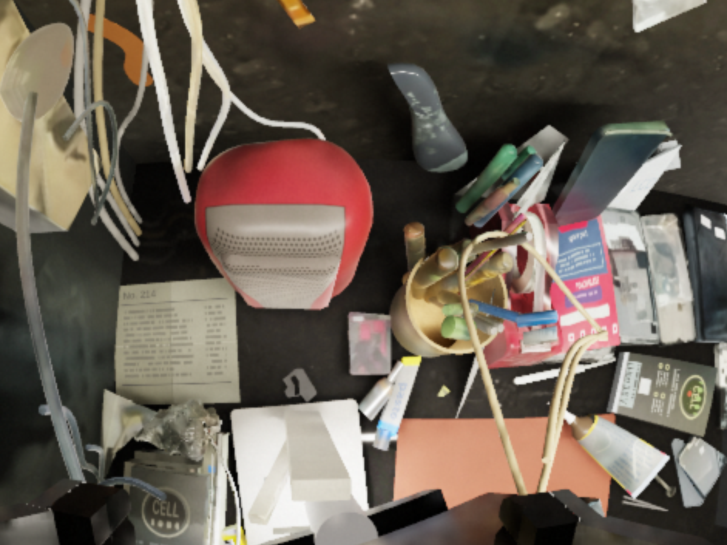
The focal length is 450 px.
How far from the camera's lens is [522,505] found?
75mm

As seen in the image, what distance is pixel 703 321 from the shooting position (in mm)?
475

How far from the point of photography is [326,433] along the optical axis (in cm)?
33.3

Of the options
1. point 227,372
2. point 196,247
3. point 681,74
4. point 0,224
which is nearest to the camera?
point 0,224

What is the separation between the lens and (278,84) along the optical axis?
0.36 meters

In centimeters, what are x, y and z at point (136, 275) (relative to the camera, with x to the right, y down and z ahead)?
(-24.3, 0.1, 44.0)

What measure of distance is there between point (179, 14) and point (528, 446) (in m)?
0.51

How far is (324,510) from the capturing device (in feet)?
0.78

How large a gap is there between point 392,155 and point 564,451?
1.248ft

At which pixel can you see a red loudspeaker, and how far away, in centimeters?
[273,233], 28.8 centimeters

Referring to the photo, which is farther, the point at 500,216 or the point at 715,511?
the point at 715,511

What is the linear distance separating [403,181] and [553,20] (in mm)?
254

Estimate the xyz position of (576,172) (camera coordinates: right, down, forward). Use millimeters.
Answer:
(177, -85, 340)

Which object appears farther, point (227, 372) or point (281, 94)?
point (227, 372)

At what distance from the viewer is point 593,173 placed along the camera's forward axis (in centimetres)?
34.1

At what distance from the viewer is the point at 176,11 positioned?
261 mm

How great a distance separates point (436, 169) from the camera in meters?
0.43

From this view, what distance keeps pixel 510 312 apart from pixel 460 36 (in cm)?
20.9
